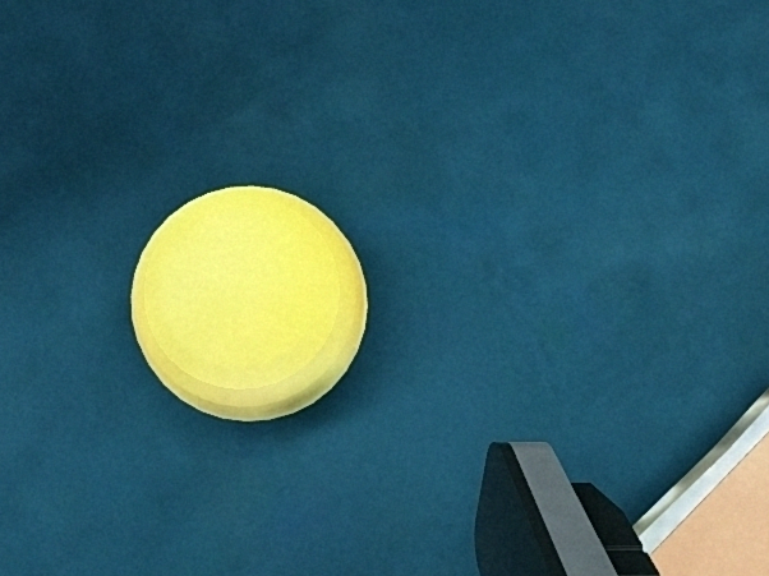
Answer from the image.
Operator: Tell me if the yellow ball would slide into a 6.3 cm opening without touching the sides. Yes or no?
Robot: Yes
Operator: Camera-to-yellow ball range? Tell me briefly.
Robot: I'd estimate 11.3 cm.
